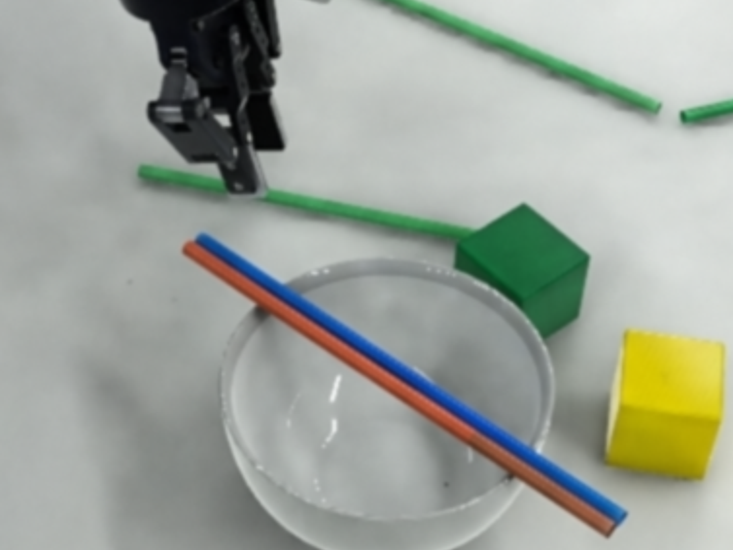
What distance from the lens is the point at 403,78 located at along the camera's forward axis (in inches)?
40.87

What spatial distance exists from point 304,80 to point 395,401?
10.20 inches

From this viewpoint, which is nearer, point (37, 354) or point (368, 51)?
point (37, 354)

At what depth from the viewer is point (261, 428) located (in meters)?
0.820

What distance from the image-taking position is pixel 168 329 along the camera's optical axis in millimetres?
899

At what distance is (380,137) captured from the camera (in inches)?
39.49

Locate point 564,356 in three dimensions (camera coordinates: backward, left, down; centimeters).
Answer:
(-89.5, -10.4, 4.3)

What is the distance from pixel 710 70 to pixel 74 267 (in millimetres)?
407

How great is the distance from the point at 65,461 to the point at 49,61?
29.9 centimetres

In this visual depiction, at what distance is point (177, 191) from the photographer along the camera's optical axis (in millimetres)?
967

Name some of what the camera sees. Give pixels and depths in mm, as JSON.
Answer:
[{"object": "green straw", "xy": [366, 212], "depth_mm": 951}, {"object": "yellow cube", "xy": [669, 389], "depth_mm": 818}, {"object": "red straw", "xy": [331, 341], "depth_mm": 780}, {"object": "blue straw", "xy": [216, 249], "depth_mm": 816}]

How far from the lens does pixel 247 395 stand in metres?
0.809

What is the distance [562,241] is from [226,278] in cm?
18.5

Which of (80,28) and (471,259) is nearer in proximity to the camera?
(471,259)

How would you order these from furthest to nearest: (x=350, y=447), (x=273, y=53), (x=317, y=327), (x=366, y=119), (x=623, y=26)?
(x=623, y=26), (x=366, y=119), (x=273, y=53), (x=350, y=447), (x=317, y=327)

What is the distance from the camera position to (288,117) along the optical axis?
101.2cm

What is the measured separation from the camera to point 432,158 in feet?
3.256

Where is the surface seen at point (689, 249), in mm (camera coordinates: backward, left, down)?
(-950, -179, -14)
